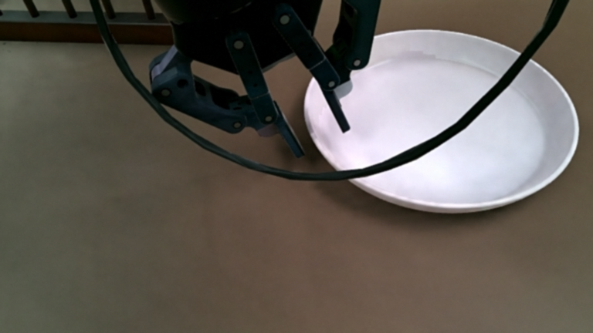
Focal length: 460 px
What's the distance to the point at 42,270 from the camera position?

approximately 278 millimeters

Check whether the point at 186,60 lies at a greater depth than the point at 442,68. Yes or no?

no

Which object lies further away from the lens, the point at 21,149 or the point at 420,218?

the point at 21,149

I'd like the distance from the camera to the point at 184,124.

approximately 358 millimeters

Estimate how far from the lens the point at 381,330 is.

approximately 241 millimeters

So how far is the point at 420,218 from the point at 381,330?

approximately 77 millimeters

